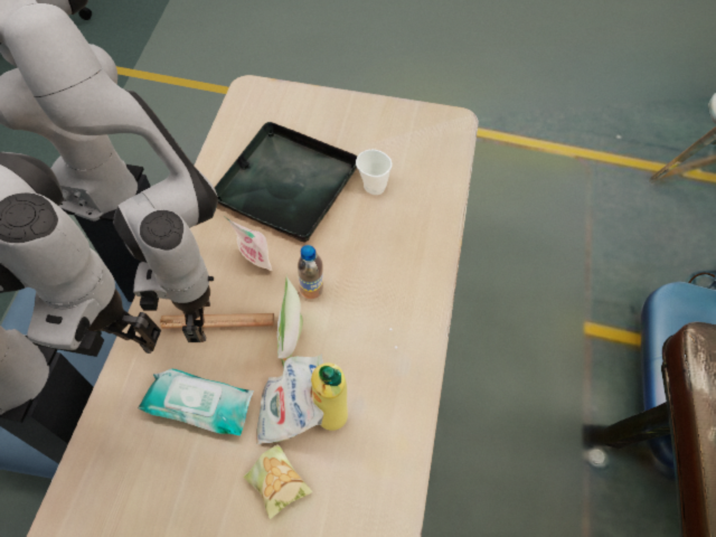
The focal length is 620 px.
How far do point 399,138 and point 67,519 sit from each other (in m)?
1.15

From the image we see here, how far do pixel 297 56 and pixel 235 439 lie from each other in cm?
212.7

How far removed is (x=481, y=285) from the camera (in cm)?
224.3

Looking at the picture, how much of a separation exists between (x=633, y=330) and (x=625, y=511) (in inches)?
24.42

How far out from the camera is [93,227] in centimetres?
156.2

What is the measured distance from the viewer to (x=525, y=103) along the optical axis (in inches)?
107.81

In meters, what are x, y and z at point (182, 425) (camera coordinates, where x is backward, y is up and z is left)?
(-1.229, -0.312, 0.348)

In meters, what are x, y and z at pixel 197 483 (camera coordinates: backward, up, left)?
(-1.171, -0.408, 0.304)

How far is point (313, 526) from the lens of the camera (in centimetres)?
113.4

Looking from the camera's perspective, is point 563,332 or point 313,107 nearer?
point 313,107

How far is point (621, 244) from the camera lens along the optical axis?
92.41 inches

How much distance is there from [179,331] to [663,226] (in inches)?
75.47

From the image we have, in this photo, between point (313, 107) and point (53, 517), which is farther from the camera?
point (313, 107)

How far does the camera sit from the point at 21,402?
123.6 cm

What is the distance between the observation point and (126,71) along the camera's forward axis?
110.70 inches

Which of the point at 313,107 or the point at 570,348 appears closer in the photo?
the point at 313,107

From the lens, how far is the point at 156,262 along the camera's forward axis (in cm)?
100.5
